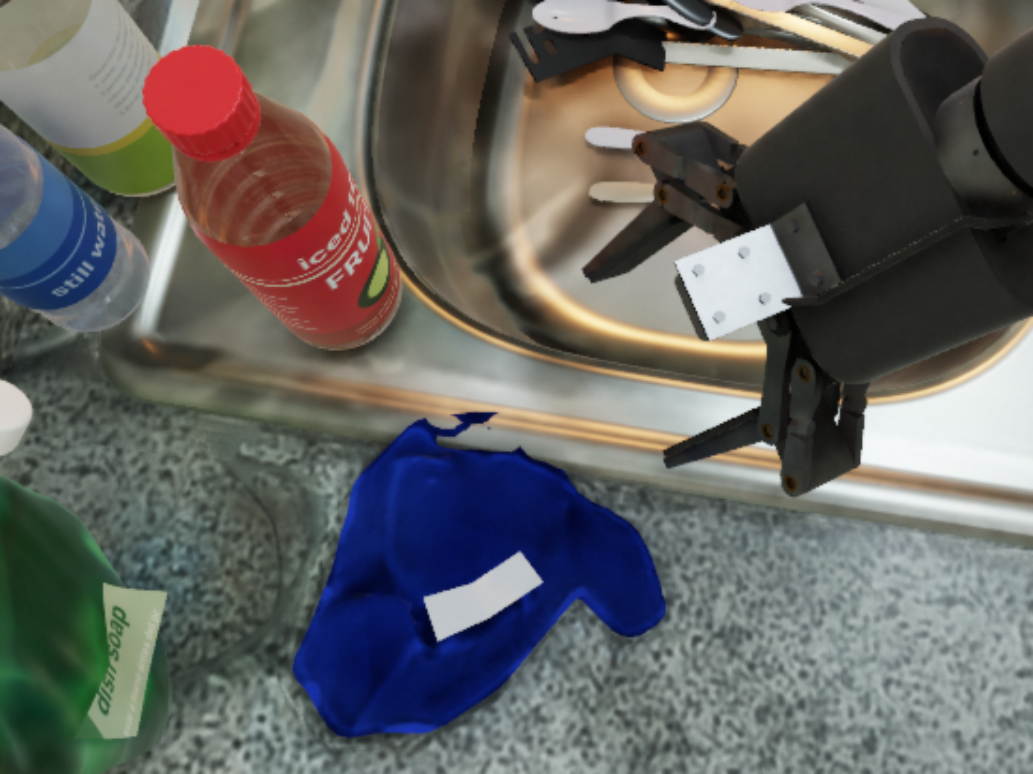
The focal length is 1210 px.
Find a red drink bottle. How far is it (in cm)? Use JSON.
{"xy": [270, 201], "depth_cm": 42.2}
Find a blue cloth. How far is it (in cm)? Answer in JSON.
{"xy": [458, 596], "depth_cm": 53.7}
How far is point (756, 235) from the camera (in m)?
0.384
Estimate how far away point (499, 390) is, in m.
0.589
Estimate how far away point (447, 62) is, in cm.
75.8
